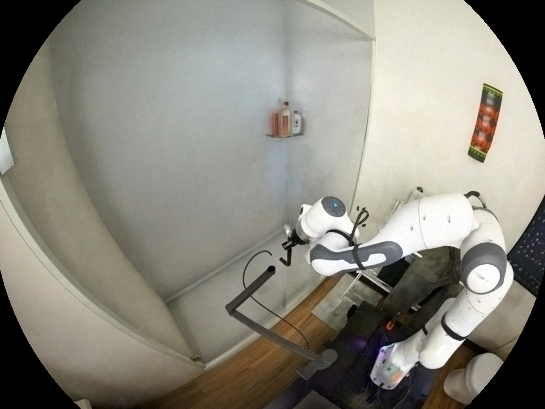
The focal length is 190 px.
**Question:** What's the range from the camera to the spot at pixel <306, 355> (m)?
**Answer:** 0.359 m

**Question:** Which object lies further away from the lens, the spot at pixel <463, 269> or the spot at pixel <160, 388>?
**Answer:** the spot at pixel <160, 388>

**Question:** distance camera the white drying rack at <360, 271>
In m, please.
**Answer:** 1.022 m

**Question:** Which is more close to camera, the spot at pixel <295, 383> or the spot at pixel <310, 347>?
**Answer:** the spot at pixel <295, 383>

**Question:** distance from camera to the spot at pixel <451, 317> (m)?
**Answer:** 0.276 m

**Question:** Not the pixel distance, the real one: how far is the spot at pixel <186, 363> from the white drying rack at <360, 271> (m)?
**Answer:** 1.200 m

